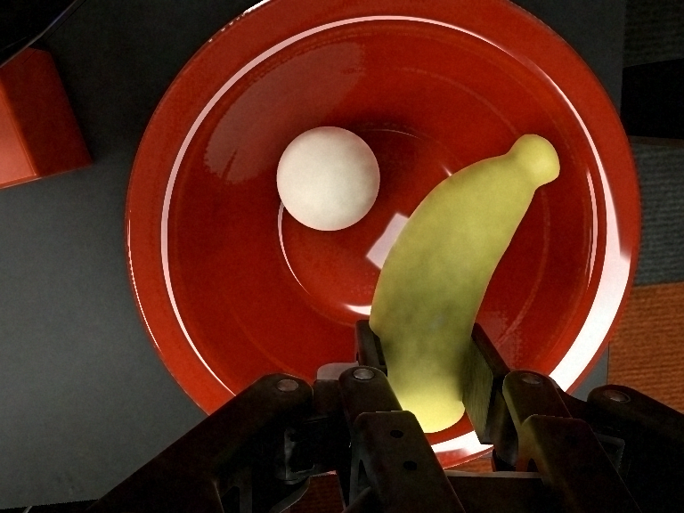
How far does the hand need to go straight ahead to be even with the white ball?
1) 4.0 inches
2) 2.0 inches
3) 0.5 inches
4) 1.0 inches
4

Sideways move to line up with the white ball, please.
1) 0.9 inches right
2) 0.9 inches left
2

